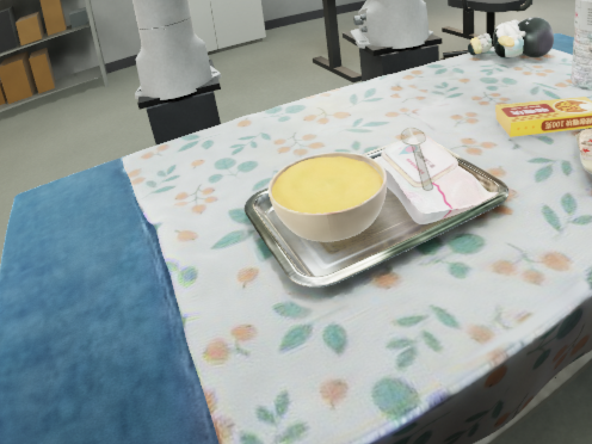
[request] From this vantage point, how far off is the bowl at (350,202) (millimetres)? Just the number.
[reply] 457
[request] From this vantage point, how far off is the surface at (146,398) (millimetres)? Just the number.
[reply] 366
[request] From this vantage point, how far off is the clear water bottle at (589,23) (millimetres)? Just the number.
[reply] 621
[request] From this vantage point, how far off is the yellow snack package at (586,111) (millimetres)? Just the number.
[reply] 577
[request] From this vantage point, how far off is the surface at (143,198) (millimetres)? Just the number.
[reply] 622
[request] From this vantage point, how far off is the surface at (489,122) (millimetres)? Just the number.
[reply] 646
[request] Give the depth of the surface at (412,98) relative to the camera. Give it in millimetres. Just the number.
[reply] 758
